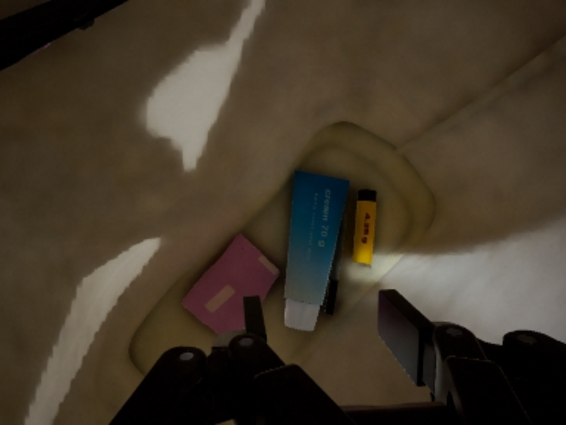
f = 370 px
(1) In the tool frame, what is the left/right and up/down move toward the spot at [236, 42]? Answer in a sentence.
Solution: The gripper should go 3.6cm to the left and 11.6cm up.
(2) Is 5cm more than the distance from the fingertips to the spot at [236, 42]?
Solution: No
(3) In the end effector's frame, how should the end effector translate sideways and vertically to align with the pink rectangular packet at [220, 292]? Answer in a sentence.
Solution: It's 5.0cm to the left and 5.2cm down.
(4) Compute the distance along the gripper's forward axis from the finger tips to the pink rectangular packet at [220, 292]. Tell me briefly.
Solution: Around 14.9cm forward.
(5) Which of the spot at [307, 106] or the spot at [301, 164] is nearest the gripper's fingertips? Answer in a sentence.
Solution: The spot at [307, 106] — that one's closer.
